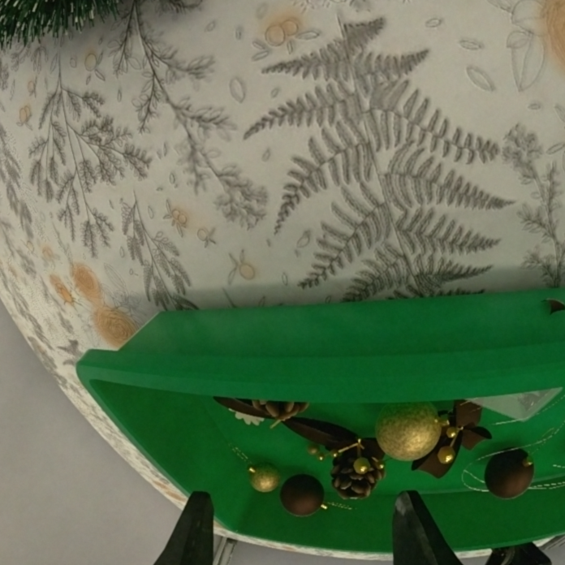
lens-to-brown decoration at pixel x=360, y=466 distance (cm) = 17.2
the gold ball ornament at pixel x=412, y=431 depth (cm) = 14.2
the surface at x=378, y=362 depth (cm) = 9.3
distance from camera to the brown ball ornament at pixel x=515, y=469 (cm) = 15.2
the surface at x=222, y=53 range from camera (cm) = 10.4
